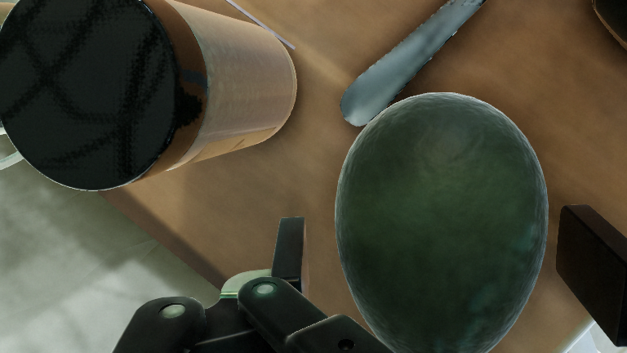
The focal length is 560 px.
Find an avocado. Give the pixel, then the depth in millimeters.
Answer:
(435, 270), 135 millimeters

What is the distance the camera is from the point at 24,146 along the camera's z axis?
0.393 feet

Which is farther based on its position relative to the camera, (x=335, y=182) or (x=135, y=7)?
(x=335, y=182)

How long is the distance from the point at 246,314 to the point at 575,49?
127 millimetres

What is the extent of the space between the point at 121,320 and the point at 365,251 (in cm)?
12.2

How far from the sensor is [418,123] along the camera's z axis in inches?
5.56

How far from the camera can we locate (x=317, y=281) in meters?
0.207

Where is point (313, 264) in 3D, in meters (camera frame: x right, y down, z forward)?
(0.000, 0.032, 0.206)

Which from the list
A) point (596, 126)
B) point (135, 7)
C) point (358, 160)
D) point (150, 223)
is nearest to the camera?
point (135, 7)

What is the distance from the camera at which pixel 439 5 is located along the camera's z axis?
7.03 inches

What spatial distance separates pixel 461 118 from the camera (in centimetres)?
14.0

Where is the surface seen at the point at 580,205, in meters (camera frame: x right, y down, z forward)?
(0.075, 0.008, 0.157)

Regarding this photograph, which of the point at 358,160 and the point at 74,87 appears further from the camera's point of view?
the point at 358,160

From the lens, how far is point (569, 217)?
0.154m

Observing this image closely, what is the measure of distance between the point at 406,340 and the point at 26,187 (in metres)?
0.190

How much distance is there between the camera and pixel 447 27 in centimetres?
16.8

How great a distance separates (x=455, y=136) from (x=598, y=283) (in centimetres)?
5.1

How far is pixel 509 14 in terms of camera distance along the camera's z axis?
17.3 centimetres
